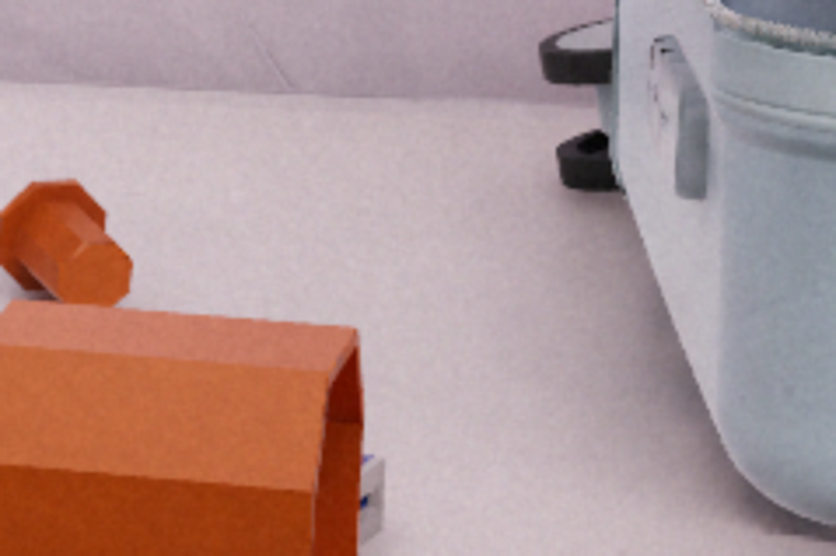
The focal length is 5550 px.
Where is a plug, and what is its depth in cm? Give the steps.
Location: (82, 264)
Endpoints: (26, 289), (104, 211)
Apparent size = sqrt((104 - 26)**2 + (289 - 211)**2) = 110 px
Real size ~ 3.1 cm
Depth = focal length * real size / apparent size = 5550 * 3.1 / 110 = 156.4 cm
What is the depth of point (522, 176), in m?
1.75
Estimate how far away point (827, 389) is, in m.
1.30
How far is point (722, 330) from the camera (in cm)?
133.2
